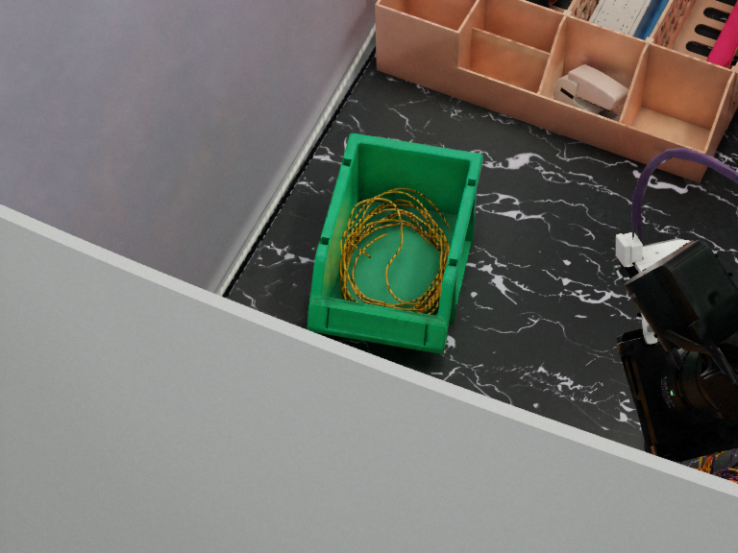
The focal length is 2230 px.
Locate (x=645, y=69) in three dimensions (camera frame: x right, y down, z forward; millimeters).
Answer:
(253, -189, 2037)

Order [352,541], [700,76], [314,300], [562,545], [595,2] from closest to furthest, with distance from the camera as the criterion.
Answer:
[562,545] < [352,541] < [314,300] < [700,76] < [595,2]

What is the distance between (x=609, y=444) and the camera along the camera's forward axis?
73.5 cm

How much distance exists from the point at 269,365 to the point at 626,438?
1.11 meters

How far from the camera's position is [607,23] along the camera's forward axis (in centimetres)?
207.6

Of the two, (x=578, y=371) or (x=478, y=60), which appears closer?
(x=578, y=371)

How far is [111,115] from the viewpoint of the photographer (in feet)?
5.34

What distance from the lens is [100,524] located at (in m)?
0.97

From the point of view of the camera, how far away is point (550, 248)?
6.518 feet

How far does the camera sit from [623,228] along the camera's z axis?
6.564ft

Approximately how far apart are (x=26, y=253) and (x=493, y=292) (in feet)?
3.84

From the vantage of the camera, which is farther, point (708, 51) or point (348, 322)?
point (708, 51)

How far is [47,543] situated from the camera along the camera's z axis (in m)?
1.02

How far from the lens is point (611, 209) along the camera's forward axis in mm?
2013

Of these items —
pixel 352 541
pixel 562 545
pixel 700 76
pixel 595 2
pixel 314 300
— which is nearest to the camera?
pixel 562 545

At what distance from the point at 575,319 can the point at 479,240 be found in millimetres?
119

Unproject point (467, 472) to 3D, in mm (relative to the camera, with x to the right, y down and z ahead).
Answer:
(35, 69, 783)

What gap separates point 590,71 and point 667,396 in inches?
21.34

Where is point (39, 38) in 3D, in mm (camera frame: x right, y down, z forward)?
(-216, -156, 1464)

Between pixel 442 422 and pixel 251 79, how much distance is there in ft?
3.79

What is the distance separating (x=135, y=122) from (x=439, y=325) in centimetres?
34.6

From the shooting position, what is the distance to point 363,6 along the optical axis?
2.12m

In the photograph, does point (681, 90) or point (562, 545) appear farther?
point (681, 90)
